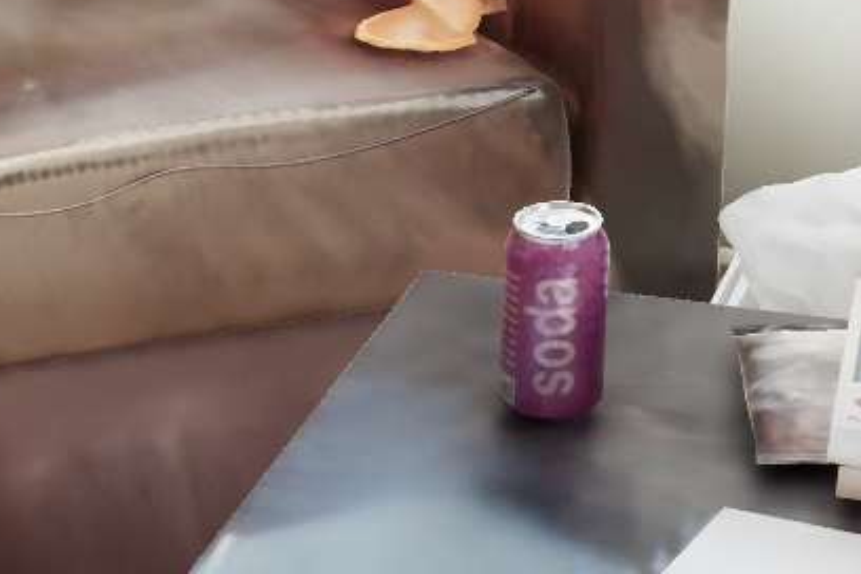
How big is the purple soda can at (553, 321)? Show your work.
Real size ≈ 13.3 cm
Opposite edges: (549, 425), (559, 200)
Size in the image = √((559 - 549)² + (425 - 200)²) = 225 px
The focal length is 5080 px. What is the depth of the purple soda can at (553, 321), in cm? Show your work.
Distance from the camera = focal length × real size / size in the image = 5080 × 13.3 / 225 = 300.3 cm
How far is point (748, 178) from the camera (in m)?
4.332
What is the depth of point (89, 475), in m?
3.485
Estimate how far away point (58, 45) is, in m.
3.471
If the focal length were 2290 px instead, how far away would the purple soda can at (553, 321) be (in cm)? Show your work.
Distance from the camera = focal length × real size / size in the image = 2290 × 13.3 / 225 = 135.4 cm
